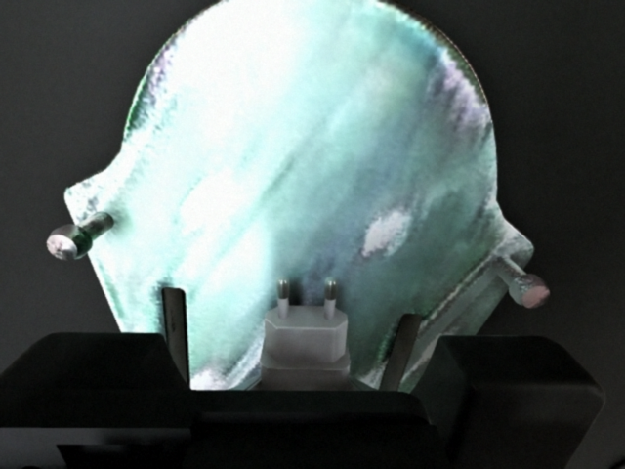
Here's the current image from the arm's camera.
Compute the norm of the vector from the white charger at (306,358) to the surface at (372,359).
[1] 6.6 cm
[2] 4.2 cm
[2] 4.2 cm

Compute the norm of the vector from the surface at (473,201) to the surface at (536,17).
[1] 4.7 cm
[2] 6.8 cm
[2] 6.8 cm

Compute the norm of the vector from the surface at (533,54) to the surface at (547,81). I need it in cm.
1.2 cm

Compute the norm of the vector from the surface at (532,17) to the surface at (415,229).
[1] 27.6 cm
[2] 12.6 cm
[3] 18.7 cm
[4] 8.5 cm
[4] 8.5 cm

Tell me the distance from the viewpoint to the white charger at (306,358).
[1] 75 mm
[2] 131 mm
[2] 131 mm

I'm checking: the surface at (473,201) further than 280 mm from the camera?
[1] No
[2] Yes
[1] No

